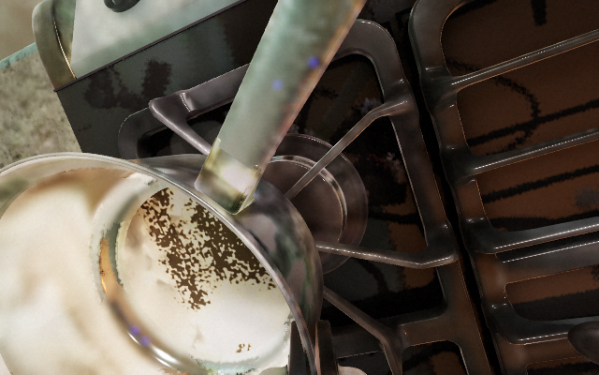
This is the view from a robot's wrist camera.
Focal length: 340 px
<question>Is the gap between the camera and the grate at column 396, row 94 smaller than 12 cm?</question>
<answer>no</answer>
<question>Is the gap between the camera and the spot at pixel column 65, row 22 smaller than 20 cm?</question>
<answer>no</answer>
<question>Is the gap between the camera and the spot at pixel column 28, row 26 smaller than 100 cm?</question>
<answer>yes</answer>
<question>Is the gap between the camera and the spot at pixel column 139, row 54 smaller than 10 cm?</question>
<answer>no</answer>
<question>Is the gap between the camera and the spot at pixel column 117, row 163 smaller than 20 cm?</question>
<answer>yes</answer>
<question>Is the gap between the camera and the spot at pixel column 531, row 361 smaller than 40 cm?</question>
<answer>yes</answer>
